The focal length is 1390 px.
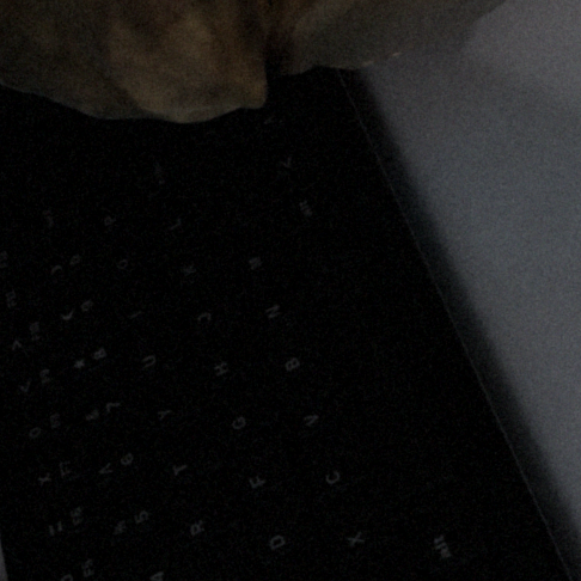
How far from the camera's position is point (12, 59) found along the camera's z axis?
0.382 m

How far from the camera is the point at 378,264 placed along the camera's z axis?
382 mm

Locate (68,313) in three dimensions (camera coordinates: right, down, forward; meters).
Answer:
(-0.066, 0.007, 0.413)

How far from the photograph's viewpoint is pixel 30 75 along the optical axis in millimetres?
388

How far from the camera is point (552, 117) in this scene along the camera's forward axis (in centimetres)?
39.8

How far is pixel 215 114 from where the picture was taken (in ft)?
1.261

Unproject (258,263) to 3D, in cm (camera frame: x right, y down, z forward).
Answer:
(-0.9, -0.8, 39.6)

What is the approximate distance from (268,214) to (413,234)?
45mm

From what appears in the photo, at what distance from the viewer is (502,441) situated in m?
0.341

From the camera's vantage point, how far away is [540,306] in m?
0.370

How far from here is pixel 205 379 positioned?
0.384 m

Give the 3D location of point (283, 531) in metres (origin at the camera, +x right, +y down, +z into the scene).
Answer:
(-0.002, 0.061, 0.348)

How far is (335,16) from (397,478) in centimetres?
12.7

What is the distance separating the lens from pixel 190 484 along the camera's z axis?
1.205 feet
